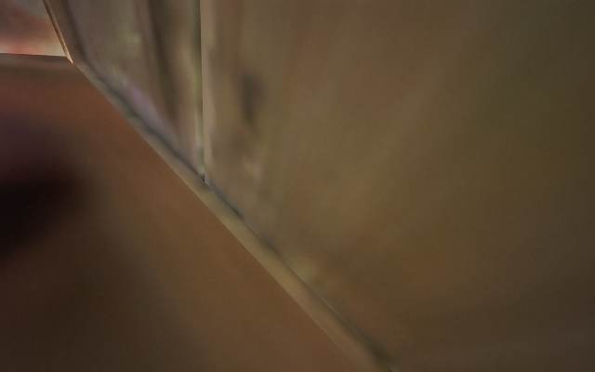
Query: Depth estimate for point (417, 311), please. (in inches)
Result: 4.6 inches from the camera.
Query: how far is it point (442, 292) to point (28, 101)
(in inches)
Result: Straight line: 17.7 inches.
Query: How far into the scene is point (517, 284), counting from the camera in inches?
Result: The camera is 3.2 inches from point (517, 284).
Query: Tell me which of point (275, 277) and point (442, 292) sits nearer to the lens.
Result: The nearer one is point (442, 292).
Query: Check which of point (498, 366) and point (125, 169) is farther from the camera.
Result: Point (125, 169) is further away.
